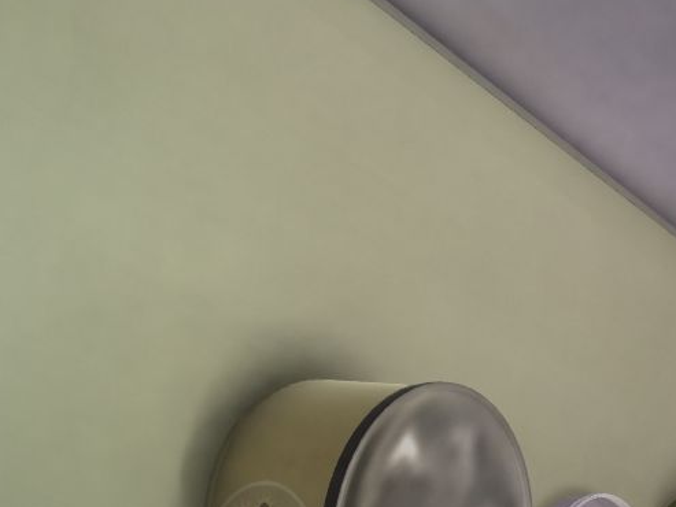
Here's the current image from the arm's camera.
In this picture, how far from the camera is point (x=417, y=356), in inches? 13.2 in
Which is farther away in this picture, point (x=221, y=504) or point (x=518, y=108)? point (x=518, y=108)
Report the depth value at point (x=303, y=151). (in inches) 12.0 in
